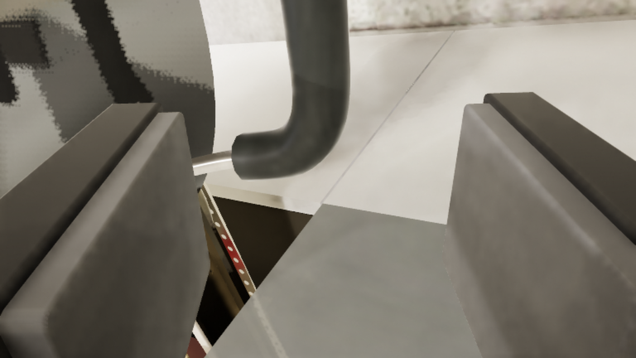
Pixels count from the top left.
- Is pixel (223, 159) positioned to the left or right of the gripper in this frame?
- That's left.
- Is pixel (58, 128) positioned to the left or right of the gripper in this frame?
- That's left.
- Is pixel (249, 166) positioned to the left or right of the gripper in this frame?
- That's left.
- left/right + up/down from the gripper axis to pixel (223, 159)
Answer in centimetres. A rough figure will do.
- Shift 3 cm to the left and 2 cm down.
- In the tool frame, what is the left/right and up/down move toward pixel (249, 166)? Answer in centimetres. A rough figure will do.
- In the gripper frame, pointing the fingers straight at pixel (249, 166) calls for a shift of 2 cm to the left and 2 cm down.
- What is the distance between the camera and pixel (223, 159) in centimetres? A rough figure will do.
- That's 12 cm.
